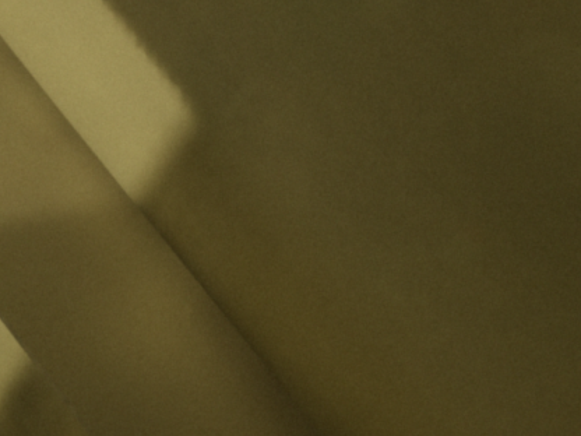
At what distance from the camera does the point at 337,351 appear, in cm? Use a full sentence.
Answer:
The point at 337,351 is at a depth of 111.2 cm.
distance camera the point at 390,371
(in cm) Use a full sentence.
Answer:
In this image, the depth of the point at 390,371 is roughly 106.3 cm.
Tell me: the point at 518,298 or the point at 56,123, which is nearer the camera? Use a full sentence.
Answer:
When the point at 518,298 and the point at 56,123 are compared by distance to the camera, the closer is the point at 518,298.
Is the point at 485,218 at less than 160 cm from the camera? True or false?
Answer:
True
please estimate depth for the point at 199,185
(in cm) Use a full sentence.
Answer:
The camera's distance to the point at 199,185 comes out to 114.3 cm.
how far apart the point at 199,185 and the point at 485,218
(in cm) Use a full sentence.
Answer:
The point at 199,185 and the point at 485,218 are 42.9 cm apart.
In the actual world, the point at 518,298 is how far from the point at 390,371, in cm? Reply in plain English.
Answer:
Straight-line distance, the point at 518,298 to the point at 390,371: 23.6 cm.
